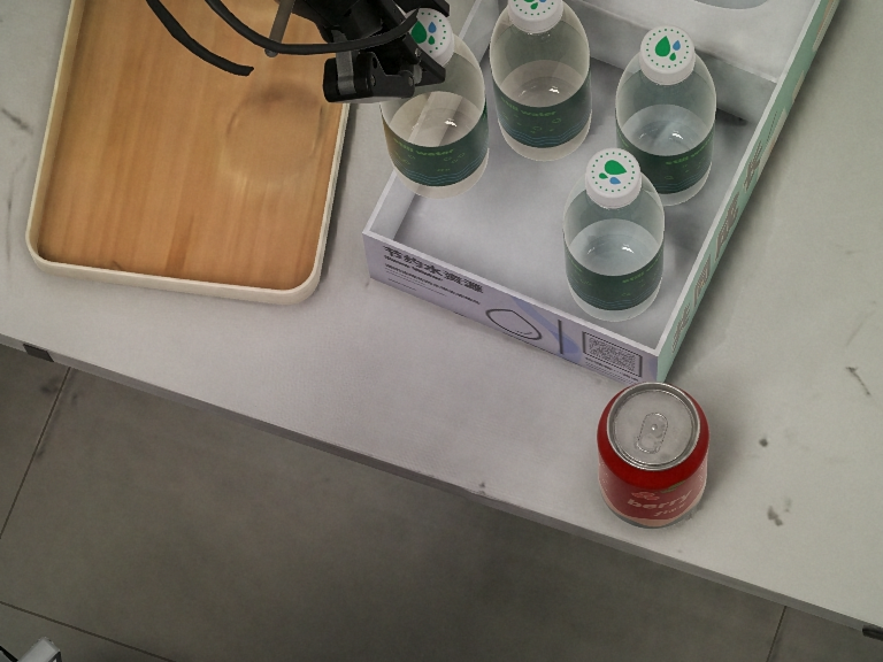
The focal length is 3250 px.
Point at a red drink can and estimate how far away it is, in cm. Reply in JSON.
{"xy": [660, 480], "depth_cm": 189.4}
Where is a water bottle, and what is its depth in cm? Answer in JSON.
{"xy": [537, 100], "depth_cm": 196.8}
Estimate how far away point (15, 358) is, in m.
2.61
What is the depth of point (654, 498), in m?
1.92
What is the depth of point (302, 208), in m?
2.07
